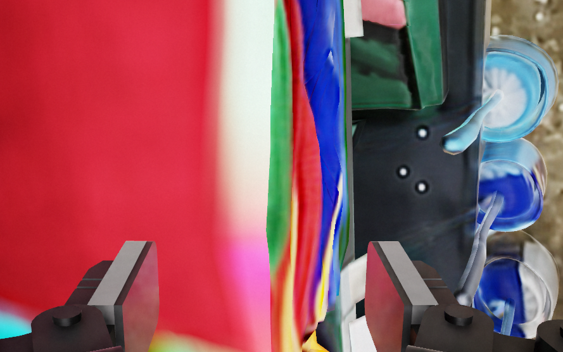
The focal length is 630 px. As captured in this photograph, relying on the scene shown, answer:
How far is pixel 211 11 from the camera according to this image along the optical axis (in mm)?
252

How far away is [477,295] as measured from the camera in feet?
2.71

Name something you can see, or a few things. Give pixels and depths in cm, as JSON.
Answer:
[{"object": "light blue round container", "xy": [515, 83], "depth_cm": 72.3}]

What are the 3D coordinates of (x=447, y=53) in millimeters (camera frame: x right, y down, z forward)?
(187, -138, 712)

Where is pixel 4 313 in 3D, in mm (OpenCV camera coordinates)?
(-154, 77, 344)

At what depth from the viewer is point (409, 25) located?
2.161ft

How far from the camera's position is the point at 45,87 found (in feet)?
0.96

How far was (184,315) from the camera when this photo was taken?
0.963ft

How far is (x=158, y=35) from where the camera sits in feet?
0.86

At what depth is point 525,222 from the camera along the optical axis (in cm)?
75.0

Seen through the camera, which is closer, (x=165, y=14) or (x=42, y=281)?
(x=165, y=14)

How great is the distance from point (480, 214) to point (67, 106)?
0.61m

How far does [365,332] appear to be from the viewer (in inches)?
15.75

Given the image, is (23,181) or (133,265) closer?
(133,265)

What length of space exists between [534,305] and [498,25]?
0.36 meters

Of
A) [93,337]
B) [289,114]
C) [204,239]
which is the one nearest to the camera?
[93,337]

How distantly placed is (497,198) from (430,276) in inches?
24.74

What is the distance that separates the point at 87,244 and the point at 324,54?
0.486 ft
